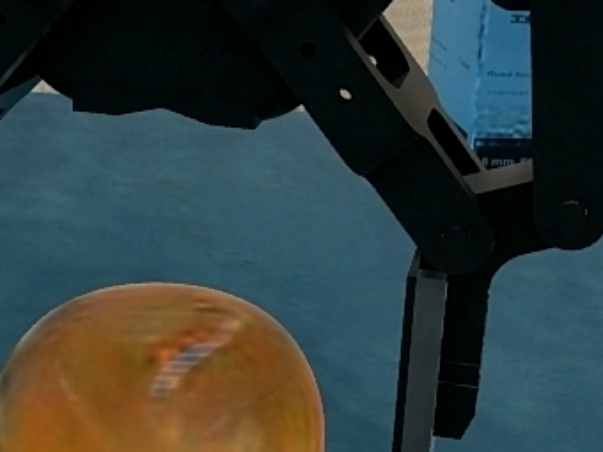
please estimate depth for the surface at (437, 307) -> The surface at (437, 307) is at a depth of 0.217 metres.
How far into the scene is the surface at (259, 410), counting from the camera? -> From the lens, the surface at (259, 410) is about 0.232 metres away.
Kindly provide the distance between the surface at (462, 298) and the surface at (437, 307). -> In the real scene, the surface at (462, 298) and the surface at (437, 307) are separated by 0.006 metres, point to point.
